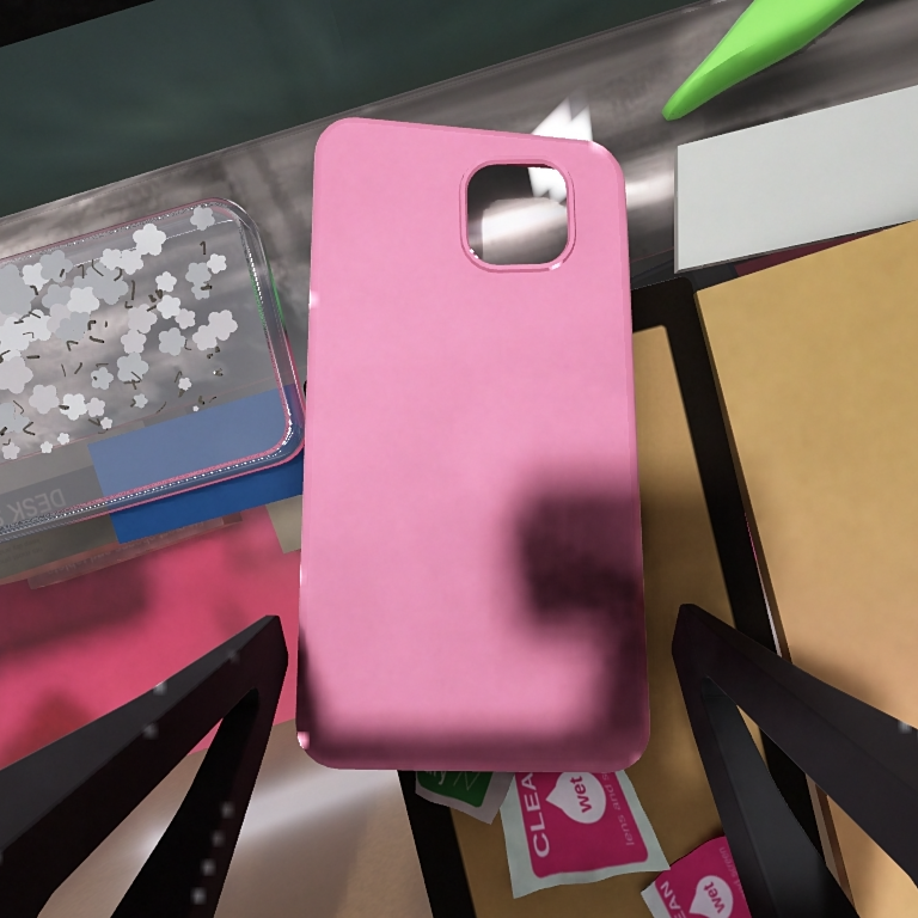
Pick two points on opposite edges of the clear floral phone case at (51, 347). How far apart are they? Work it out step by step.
Physical span ≈ 6.7 cm
Edges: (26, 251), (97, 516)
Span in the image = sqrt((97 - 26)^2 + (516 - 251)^2) = 274 px
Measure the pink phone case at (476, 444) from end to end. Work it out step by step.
Physical span ≈ 15.1 cm
Edges: (471, 770), (482, 129)
Span in the image = sqrt((482 - 471)^2 + (770 - 129)^2) = 641 px
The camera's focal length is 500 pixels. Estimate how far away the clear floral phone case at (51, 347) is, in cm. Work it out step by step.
Depth = focal length * physical span / span in the image = 500 * 6.7 / 274 = 12.2 cm
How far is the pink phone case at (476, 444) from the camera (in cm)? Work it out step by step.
Depth = focal length * physical span / span in the image = 500 * 15.1 / 641 = 11.8 cm
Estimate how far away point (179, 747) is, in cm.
7.5
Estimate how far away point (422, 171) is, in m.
0.120
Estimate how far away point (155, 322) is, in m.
0.121
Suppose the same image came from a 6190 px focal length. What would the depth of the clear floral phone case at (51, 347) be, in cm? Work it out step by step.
Depth = focal length * physical span / span in the image = 6190 * 6.7 / 274 = 151.4 cm
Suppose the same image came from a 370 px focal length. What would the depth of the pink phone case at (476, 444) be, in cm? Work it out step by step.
Depth = focal length * physical span / span in the image = 370 * 15.1 / 641 = 8.7 cm
